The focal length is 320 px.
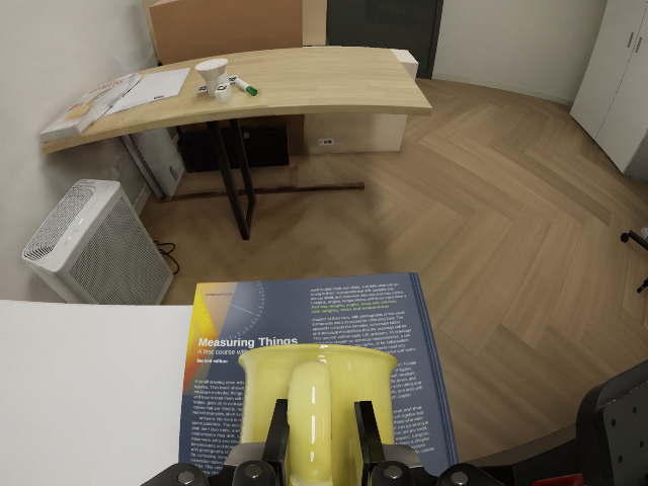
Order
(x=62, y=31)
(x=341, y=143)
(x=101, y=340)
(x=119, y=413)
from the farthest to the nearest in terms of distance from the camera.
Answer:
(x=341, y=143), (x=62, y=31), (x=101, y=340), (x=119, y=413)

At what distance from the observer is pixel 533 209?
4.667ft

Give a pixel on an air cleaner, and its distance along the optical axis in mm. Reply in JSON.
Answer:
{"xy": [78, 235], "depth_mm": 673}

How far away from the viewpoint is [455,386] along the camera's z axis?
90.3 centimetres

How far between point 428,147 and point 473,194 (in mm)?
437

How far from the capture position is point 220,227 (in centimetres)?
135.1

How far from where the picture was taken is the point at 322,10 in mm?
1183

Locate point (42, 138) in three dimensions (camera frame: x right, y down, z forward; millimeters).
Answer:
(-937, -348, 709)

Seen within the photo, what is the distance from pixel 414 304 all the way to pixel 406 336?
0.032 metres

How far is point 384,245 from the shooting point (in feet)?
4.192

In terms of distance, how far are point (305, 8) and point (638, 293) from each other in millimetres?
2195

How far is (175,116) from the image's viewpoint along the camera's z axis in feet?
2.335

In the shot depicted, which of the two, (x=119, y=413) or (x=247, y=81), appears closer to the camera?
(x=119, y=413)

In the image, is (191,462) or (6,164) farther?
(6,164)

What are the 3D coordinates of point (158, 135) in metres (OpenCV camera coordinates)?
(-0.842, -0.548, 1.388)

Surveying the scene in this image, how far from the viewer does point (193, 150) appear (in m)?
1.453

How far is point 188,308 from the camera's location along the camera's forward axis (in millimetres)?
308

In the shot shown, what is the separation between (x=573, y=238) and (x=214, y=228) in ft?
5.907
